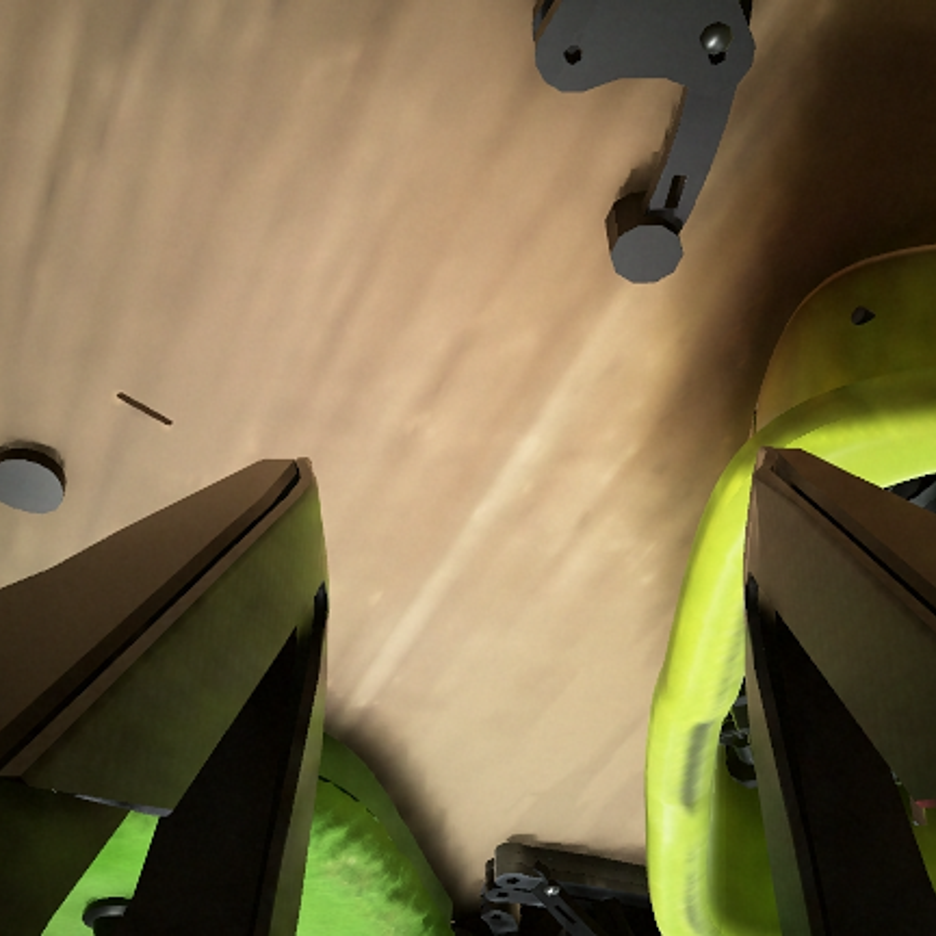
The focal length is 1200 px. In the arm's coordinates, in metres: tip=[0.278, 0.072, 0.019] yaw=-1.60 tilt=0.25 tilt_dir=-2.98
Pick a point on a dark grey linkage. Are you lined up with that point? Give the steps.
Dark grey linkage: pixel (644, 29)
Going straight down, the gripper lands at: (506, 43)
Offset right in the image ~ 0.018 m
Offset up in the image ~ 0.007 m
Image right, in the arm's axes = (cos(yaw), sin(yaw)) = (cos(-1.60), sin(-1.60)) = (-0.029, -1.000)
Image up, in the arm's axes = (-sin(yaw), cos(yaw)) = (1.000, -0.029)
Move = offset right * image right + offset up * image up = 0.018 * (-0.029, -1.000) + 0.007 * (1.000, -0.029) = (0.006, -0.018) m
New position = tip + move = (0.278, 0.072) + (0.006, -0.018) = (0.284, 0.054) m
Length of the move = sqrt(0.006**2 + (-0.018)**2) = 0.019 m
Lined up (within 0.02 m)? 0.019 < 0.02, so yes
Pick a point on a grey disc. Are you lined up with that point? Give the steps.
Grey disc: pixel (27, 475)
Going straight down, the gripper lands at: (506, 43)
Offset right in the image ~ -0.088 m
Offset up in the image ~ -0.079 m
Image right, in the arm's axes = (cos(yaw), sin(yaw)) = (cos(-1.60), sin(-1.60)) = (-0.029, -1.000)
Image up, in the arm's axes = (-sin(yaw), cos(yaw)) = (1.000, -0.029)
Move = offset right * image right + offset up * image up = -0.088 * (-0.029, -1.000) + (-0.079) * (1.000, -0.029) = (-0.076, 0.090) m
New position = tip + move = (0.278, 0.072) + (-0.076, 0.090) = (0.202, 0.162) m
Length of the move = sqrt((-0.076)**2 + 0.090**2) = 0.118 m
Lined up (within 0.02 m)? 0.118 >= 0.02, so no
